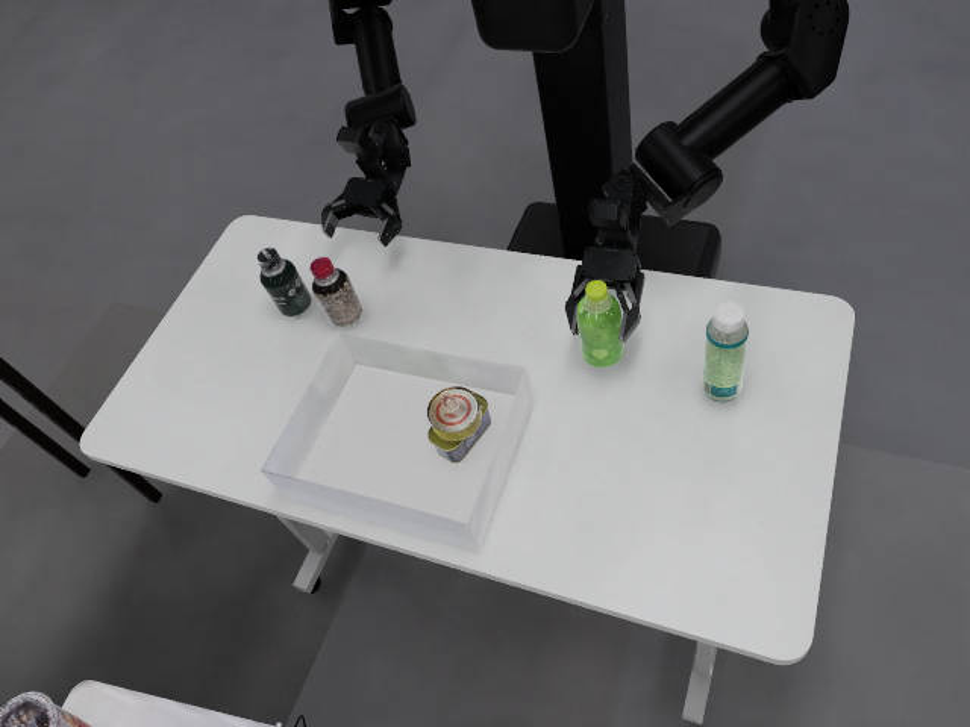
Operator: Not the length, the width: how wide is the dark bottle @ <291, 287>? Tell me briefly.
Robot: 2.6 inches, roughly.
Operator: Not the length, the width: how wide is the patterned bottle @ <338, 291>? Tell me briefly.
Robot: 2.5 inches, roughly.
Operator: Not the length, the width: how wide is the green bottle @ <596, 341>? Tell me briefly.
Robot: 2.3 inches, roughly.
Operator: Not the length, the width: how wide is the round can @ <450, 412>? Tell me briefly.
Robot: 3.2 inches, roughly.
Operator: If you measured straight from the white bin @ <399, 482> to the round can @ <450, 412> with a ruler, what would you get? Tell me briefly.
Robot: Around 5.6 inches.
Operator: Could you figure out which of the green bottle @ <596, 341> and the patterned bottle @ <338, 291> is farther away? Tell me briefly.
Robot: It's the patterned bottle.
